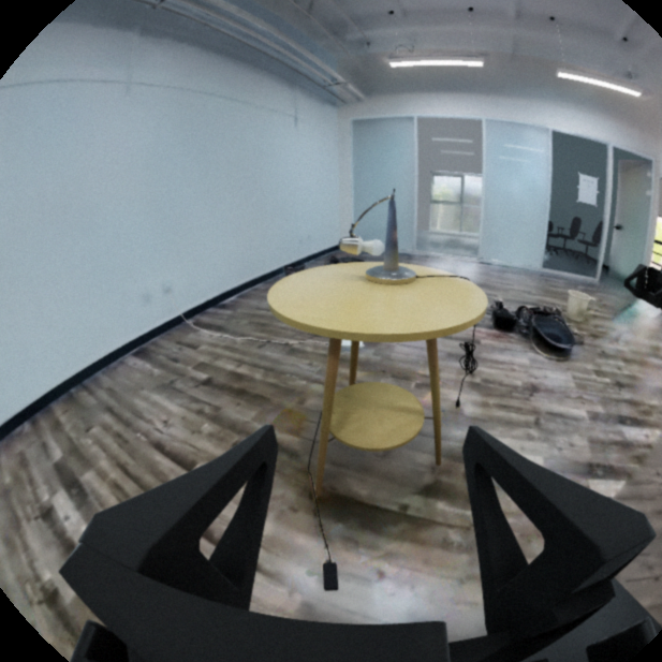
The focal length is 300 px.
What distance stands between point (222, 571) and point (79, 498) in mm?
1475

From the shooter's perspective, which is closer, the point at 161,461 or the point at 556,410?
the point at 161,461

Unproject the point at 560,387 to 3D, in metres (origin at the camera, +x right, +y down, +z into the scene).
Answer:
(1.367, 0.341, 1.380)

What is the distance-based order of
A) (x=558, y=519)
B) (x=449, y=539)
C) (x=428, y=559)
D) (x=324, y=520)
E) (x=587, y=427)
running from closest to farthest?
1. (x=558, y=519)
2. (x=428, y=559)
3. (x=449, y=539)
4. (x=324, y=520)
5. (x=587, y=427)

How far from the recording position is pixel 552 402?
1.28 meters

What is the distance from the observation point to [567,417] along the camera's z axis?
1.16m

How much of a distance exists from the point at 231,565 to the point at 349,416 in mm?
952

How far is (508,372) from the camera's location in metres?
1.58

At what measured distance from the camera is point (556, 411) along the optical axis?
1215mm

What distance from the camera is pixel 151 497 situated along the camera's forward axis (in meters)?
0.05

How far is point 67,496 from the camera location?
2.689ft

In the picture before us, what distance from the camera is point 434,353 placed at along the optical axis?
0.85 meters

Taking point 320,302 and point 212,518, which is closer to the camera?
point 212,518

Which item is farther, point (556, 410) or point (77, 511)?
point (556, 410)

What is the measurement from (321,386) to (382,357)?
46.7 centimetres

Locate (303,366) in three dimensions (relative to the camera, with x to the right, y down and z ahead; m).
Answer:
(-0.170, 0.215, 1.794)

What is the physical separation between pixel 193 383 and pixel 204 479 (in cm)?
180.1

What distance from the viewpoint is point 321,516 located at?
894 mm

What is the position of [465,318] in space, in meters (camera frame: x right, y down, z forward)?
(0.288, -0.028, 0.594)

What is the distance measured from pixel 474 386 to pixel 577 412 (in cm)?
63.8

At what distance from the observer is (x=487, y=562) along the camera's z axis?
6.7cm

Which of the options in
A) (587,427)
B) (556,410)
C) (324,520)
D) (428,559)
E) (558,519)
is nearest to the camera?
(558,519)

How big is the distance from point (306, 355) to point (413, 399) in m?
0.98
